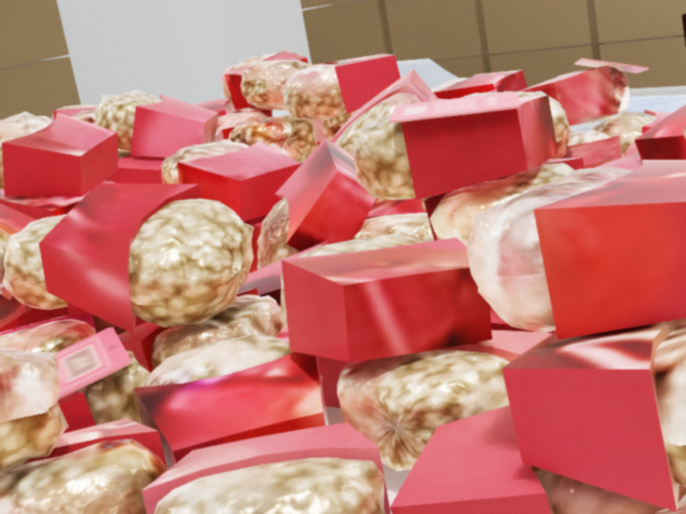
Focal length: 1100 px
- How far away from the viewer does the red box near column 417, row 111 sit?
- 48.4 cm
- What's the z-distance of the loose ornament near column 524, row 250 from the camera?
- 30.4 cm
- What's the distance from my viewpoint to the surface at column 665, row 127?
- 62.5 cm
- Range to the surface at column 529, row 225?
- 30.4 cm
